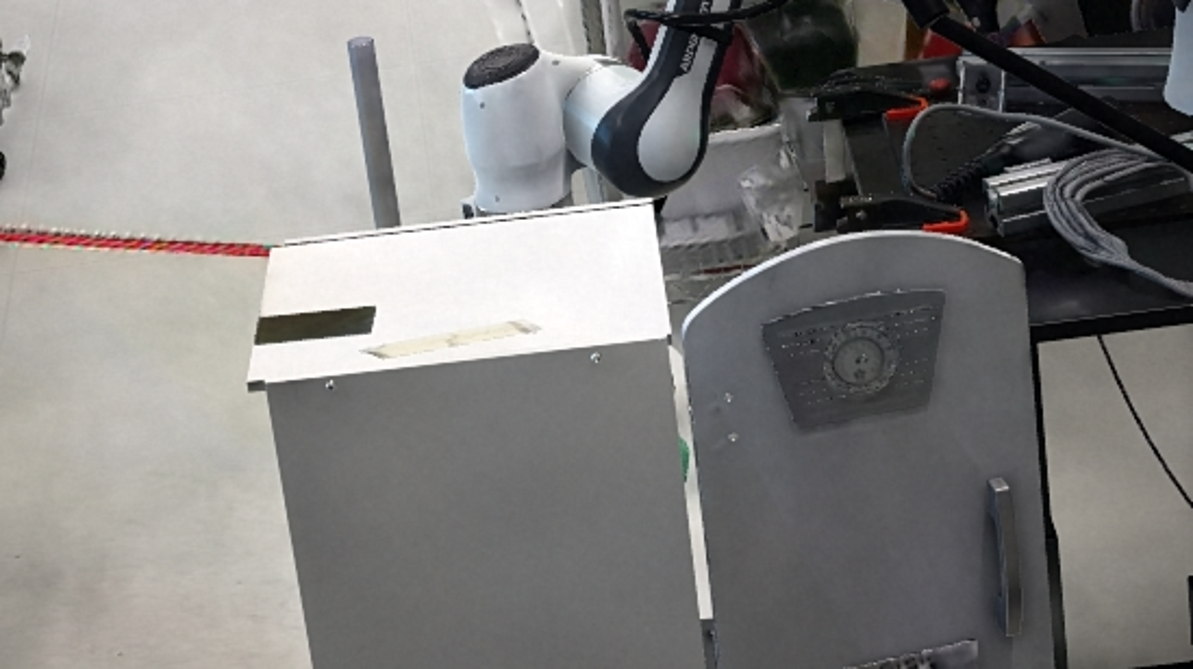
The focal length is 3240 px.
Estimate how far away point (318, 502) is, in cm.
235.3
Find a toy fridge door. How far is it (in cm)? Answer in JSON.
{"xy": [850, 361], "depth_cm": 232.9}
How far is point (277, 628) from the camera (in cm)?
364.2
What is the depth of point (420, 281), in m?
2.452
